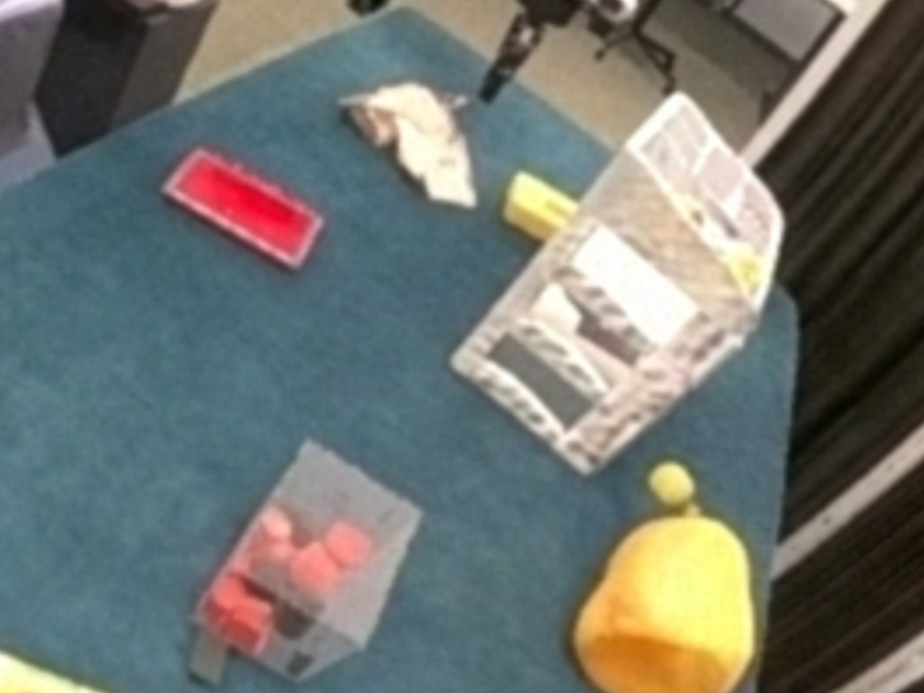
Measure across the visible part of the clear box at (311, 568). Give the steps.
True size ~ 8.4 cm
Edges: (248, 528), (379, 612)
Apparent size = sqrt((379 - 248)**2 + (612 - 528)**2) = 156 px
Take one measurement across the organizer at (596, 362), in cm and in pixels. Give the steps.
True size ~ 16.5 cm
Edges: (560, 226), (727, 360)
Apparent size = sqrt((727 - 560)**2 + (360 - 226)**2) = 214 px
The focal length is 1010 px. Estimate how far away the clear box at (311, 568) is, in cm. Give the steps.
Depth = focal length * true size / apparent size = 1010 * 8.4 / 156 = 54.4 cm
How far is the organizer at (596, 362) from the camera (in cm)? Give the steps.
Depth = focal length * true size / apparent size = 1010 * 16.5 / 214 = 77.9 cm
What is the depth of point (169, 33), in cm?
108.0
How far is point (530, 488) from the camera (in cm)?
76.1
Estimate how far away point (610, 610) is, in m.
0.628
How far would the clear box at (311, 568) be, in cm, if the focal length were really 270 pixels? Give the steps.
Depth = focal length * true size / apparent size = 270 * 8.4 / 156 = 14.5 cm
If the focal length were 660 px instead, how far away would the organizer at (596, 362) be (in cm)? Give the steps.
Depth = focal length * true size / apparent size = 660 * 16.5 / 214 = 50.9 cm
